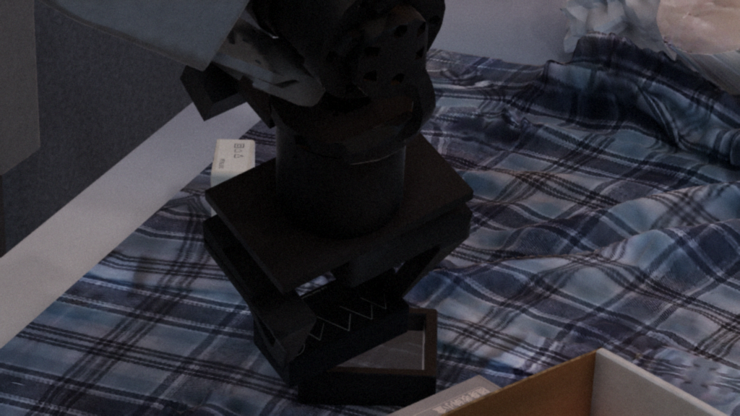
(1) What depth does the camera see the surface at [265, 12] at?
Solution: About 0.837 meters
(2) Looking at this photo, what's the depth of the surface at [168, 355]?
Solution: About 1.094 meters
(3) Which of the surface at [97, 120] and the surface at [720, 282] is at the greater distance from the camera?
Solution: The surface at [97, 120]
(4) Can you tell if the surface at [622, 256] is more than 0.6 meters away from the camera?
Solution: Yes
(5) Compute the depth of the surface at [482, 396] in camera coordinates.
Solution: About 0.984 meters
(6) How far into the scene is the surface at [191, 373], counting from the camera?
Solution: About 1.078 meters
